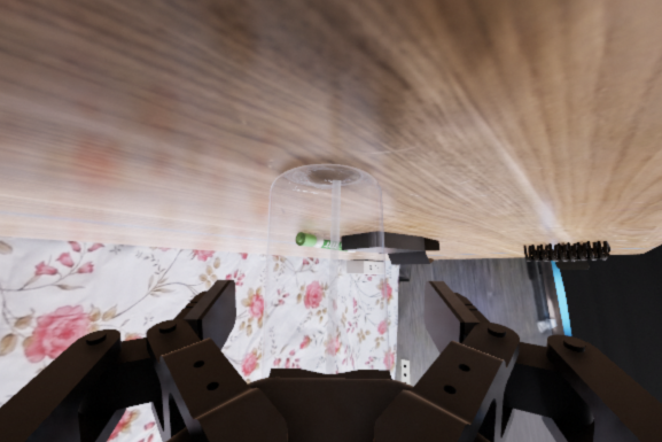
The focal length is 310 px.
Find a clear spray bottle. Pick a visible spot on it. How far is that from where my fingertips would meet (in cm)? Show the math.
Where the fingertips would meet: at (329, 295), depth ≈ 14.8 cm
Clear spray bottle: at (318, 293), depth ≈ 12.9 cm
Ahead = object depth - fingertip depth = 12.9 - 14.8 = -1.9 cm
Right of the fingertips ≈ -0.5 cm
Down from the fingertips ≈ -0.7 cm
Straight-line distance = √(ahead² + right² + down²) = √((-1.9)² + (-0.5)² + (-0.7)²) = 2.1 cm
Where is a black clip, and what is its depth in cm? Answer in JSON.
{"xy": [562, 257], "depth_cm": 49.8}
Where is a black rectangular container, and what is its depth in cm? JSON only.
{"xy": [394, 245], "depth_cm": 39.3}
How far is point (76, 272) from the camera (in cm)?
52.3
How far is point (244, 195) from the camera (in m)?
0.216
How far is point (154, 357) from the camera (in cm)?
8.6
